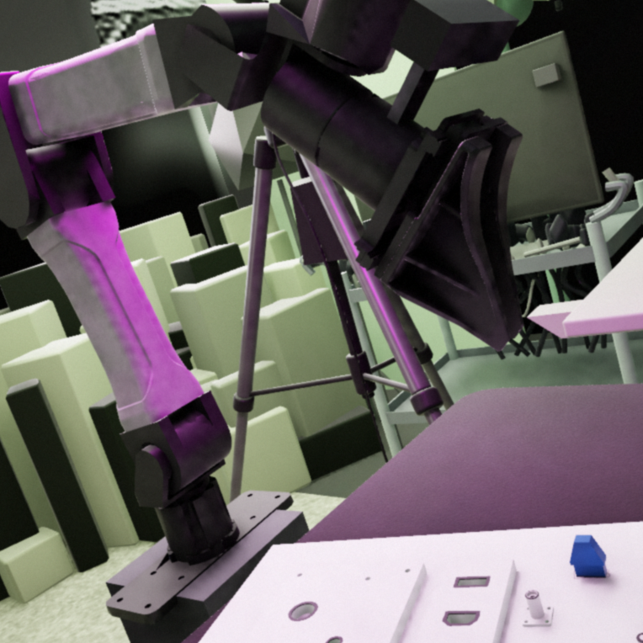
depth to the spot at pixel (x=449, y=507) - 63.1 cm
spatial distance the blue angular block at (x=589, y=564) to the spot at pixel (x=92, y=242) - 46.0 cm
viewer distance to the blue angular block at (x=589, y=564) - 46.9 cm
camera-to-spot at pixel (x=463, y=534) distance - 56.9 cm
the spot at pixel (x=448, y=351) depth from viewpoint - 230.1 cm
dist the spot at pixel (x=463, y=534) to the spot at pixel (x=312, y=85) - 35.2 cm
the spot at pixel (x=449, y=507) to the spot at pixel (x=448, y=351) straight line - 169.6 cm
